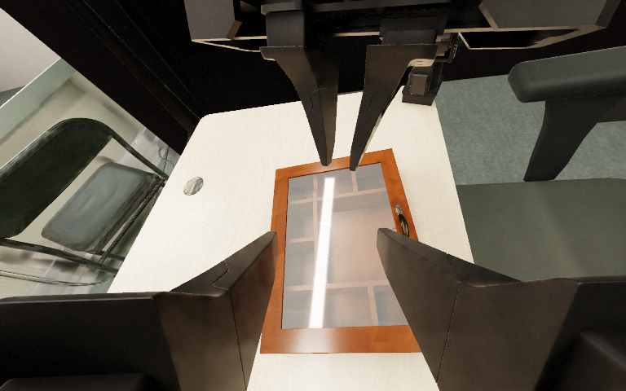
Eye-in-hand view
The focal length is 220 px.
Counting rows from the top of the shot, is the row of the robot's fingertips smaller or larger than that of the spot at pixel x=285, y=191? Larger
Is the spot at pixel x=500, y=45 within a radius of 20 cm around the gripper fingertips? Yes
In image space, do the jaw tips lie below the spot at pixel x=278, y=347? No
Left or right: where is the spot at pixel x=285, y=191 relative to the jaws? left
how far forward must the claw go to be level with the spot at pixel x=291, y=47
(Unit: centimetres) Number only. 3.3
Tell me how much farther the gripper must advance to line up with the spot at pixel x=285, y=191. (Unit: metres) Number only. 0.246
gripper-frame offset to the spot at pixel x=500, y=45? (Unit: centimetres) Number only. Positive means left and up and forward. [-9.5, 9.4, 4.1]
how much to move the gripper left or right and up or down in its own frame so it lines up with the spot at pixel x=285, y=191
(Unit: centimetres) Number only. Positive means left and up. [4.3, -5.0]
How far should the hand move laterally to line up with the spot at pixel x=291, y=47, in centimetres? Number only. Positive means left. 1.7
